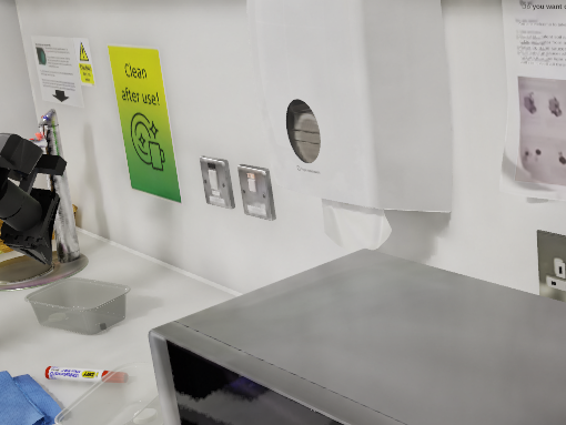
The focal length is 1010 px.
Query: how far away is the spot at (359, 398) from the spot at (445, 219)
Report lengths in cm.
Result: 52.8
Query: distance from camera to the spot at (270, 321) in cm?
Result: 97.8
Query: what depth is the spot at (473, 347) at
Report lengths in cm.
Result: 86.4
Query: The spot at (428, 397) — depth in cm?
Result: 78.8
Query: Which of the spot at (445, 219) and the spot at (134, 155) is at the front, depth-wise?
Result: spot at (445, 219)
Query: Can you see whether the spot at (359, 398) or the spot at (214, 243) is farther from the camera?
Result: spot at (214, 243)
